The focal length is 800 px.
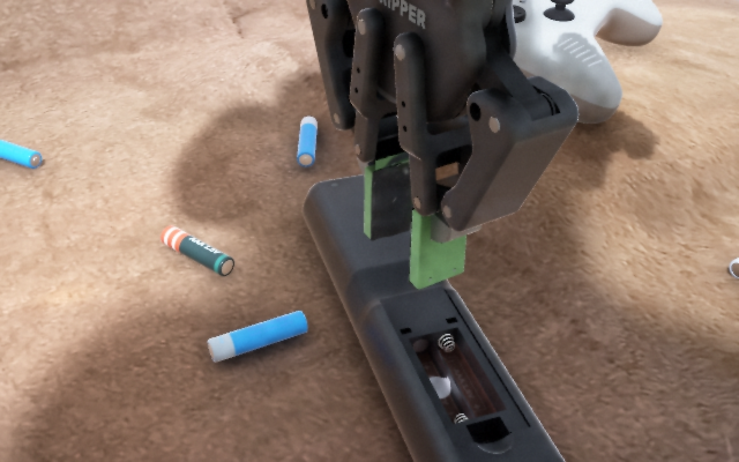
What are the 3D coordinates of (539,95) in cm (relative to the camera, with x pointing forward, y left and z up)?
(24.4, -5.2, 4.2)

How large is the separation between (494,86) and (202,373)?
0.584 feet

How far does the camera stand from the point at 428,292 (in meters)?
0.351

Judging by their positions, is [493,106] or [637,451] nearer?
[493,106]

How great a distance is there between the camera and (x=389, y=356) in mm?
322

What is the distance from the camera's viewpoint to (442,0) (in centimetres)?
24.9

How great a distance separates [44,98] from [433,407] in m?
0.380

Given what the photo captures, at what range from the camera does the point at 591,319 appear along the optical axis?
0.362 m

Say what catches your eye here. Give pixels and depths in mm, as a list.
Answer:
- blue battery [273,327]: 348 mm

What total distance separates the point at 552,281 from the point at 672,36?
0.284 meters

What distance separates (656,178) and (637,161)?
0.014 metres

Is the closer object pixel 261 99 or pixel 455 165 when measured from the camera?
pixel 455 165

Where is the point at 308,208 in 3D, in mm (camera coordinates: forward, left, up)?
(418, 32, 12)

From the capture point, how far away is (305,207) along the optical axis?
16.63 inches

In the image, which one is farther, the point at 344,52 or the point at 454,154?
the point at 344,52

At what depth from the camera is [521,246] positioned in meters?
0.392

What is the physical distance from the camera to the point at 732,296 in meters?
0.386

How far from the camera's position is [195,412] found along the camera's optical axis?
0.322 m
